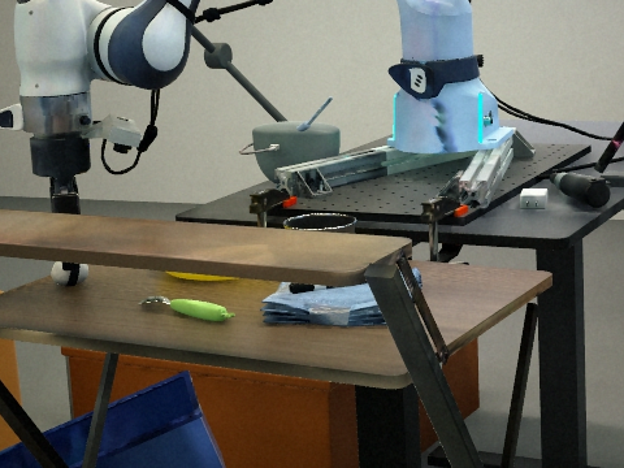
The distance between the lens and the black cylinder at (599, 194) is 2.0 meters.
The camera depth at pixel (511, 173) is 2.3 meters.
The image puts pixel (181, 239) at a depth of 1.5 meters.
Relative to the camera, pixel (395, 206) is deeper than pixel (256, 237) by 0.5 meters.
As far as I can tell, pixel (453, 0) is 2.2 meters from the camera.
